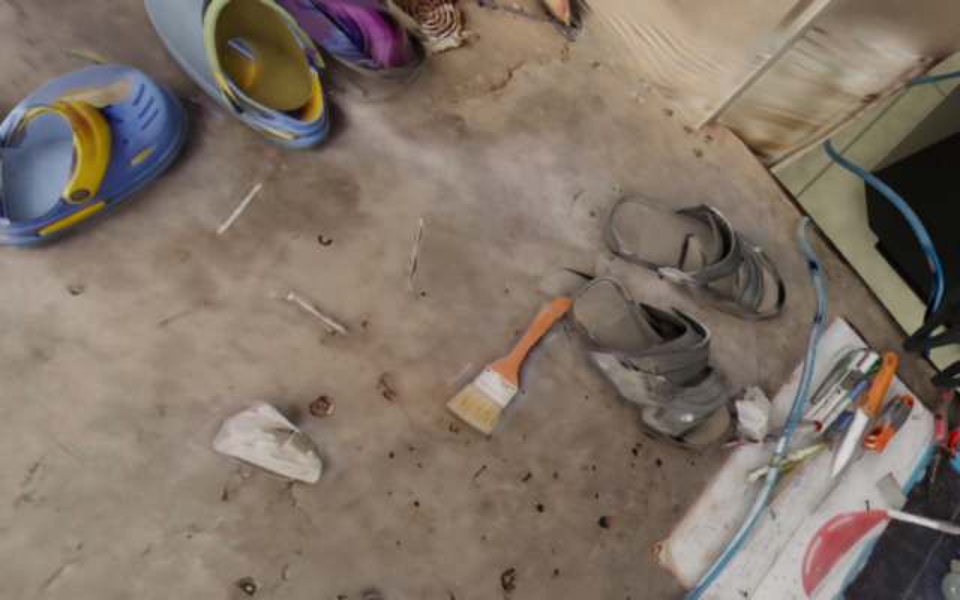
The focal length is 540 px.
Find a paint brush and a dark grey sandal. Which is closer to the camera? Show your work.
Paint brush: at (468, 407), depth ≈ 57.2 cm
Dark grey sandal: at (698, 240), depth ≈ 66.9 cm
Compare the depths: 57.2 < 66.9
Answer: paint brush
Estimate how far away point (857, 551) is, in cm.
64.3
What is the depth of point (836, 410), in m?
0.673
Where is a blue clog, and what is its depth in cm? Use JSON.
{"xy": [83, 135], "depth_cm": 48.5}
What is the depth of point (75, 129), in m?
0.484
